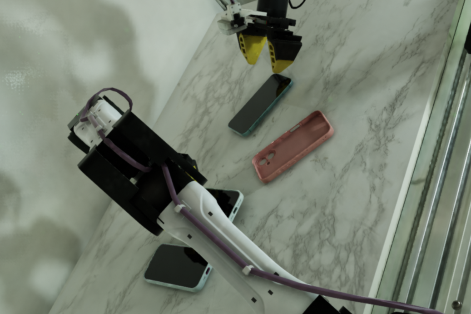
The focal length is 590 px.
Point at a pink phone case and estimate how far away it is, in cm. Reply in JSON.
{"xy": [302, 142], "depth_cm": 101.0}
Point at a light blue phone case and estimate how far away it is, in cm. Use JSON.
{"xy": [198, 288], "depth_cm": 94.5}
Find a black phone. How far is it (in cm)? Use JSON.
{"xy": [185, 266], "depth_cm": 99.1}
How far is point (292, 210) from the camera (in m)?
0.927
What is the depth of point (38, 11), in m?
1.220
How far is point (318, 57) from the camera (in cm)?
114.4
